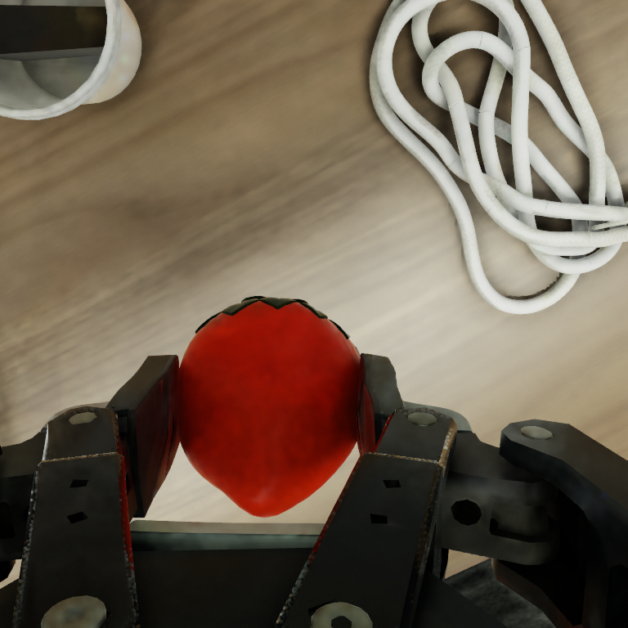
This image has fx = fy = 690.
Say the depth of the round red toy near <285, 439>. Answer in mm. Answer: 145 millimetres.
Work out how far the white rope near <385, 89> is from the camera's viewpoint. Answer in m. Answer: 0.266 metres.
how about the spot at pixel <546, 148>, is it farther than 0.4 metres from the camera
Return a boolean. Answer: False
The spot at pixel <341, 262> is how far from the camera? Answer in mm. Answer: 297 millimetres.
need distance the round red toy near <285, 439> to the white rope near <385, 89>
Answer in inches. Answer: 6.6 inches.
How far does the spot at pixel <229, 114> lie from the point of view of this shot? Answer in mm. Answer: 282 millimetres.
